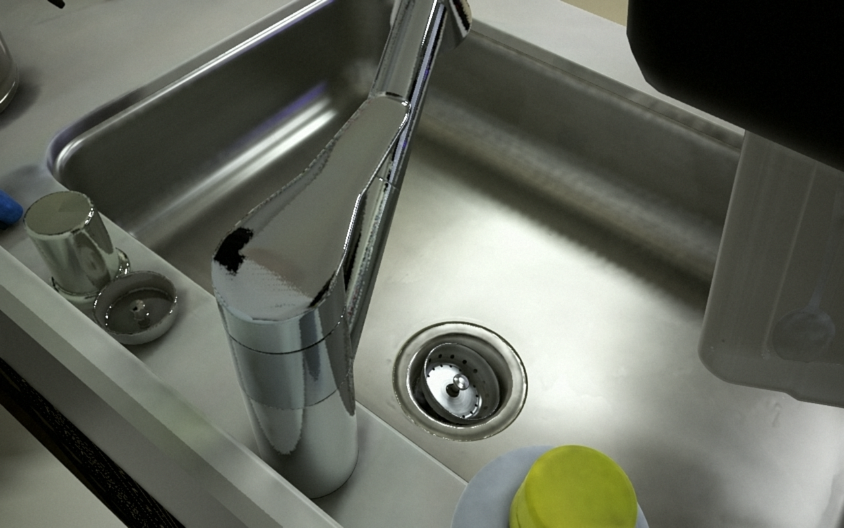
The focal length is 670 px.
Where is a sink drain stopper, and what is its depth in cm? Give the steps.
Location: (124, 309)
Edge pixels: (92, 307), (177, 307)
Span in pixels = 177 - 92 = 85 px
Real span ≈ 5.3 cm
Depth = focal length × real span / span in pixels = 670 × 5.3 / 85 = 41.8 cm
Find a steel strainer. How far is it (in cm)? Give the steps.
Location: (457, 392)
Edge pixels: (428, 353), (490, 415)
Span in pixels = √((490 - 428)² + (415 - 353)²) = 88 px
Real span ≈ 8.0 cm
Depth = focal length × real span / span in pixels = 670 × 8.0 / 88 = 60.9 cm
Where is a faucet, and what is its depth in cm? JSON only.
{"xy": [280, 258], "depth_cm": 25.8}
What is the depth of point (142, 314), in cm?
44.8
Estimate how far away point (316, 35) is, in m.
0.77
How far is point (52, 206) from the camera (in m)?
0.42
